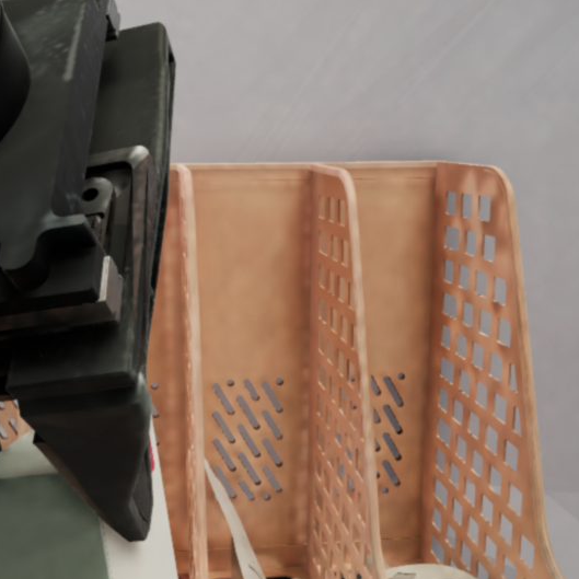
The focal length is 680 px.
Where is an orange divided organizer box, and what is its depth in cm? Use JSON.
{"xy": [296, 235], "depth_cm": 42.7}
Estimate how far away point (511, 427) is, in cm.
34.7
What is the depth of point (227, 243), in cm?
42.5
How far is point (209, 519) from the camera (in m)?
0.460
